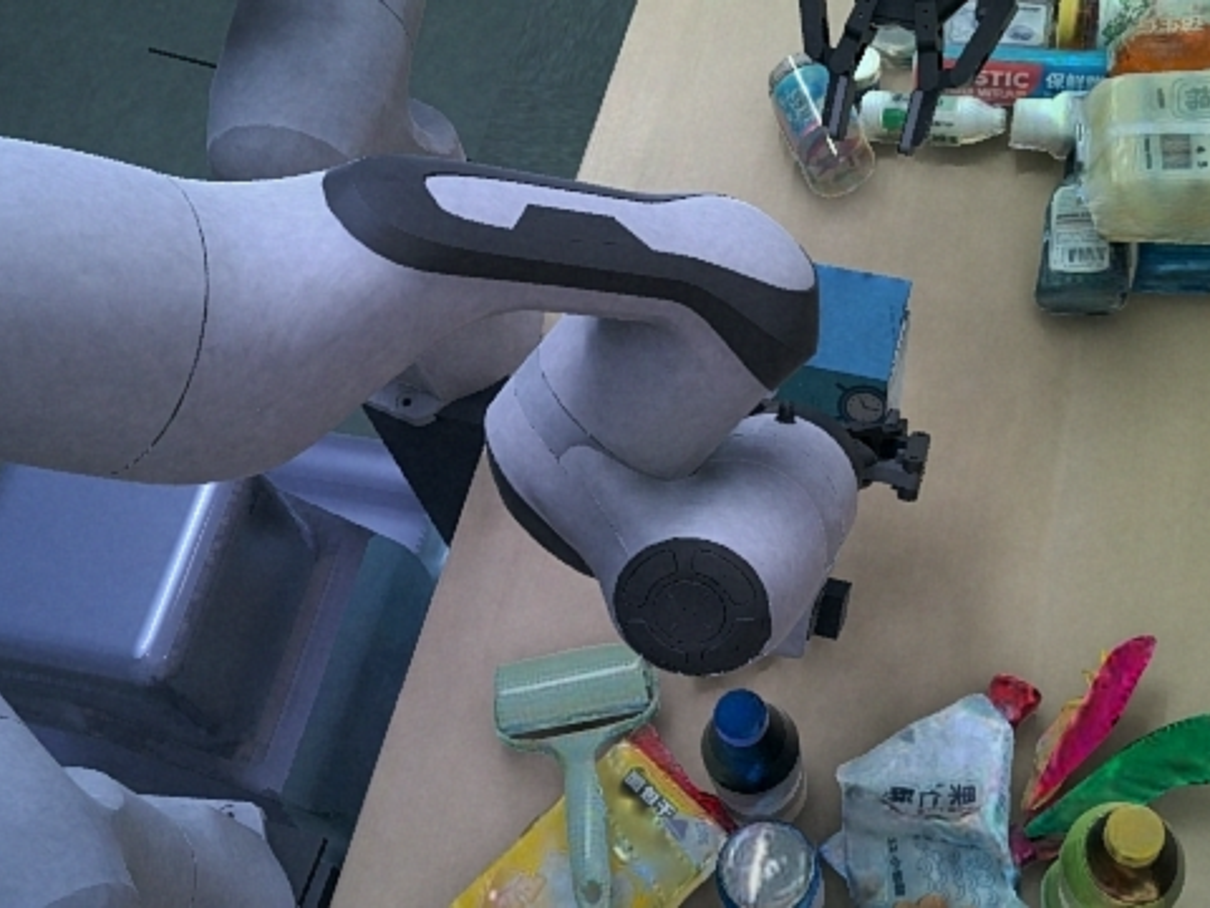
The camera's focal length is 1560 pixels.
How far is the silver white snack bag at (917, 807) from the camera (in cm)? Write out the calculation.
Real size ≈ 10.5 cm
Edge pixels: (842, 814), (1008, 800)
Apparent size = √((1008 − 842)² + (814 − 800)²) = 167 px
Depth = focal length × real size ÷ apparent size = 1560 × 10.5 ÷ 167 = 98.1 cm
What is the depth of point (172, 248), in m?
0.513
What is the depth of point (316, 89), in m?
0.892
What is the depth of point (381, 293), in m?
0.559
